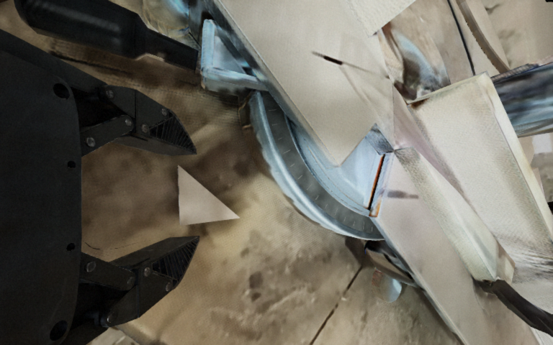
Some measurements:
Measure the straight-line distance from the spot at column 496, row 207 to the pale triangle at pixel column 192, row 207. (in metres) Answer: 0.319
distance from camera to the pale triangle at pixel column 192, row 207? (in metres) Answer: 0.183
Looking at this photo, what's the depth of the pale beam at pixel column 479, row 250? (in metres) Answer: 0.232
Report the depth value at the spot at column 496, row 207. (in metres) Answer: 0.242
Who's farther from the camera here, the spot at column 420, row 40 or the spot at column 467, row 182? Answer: spot at column 420, row 40
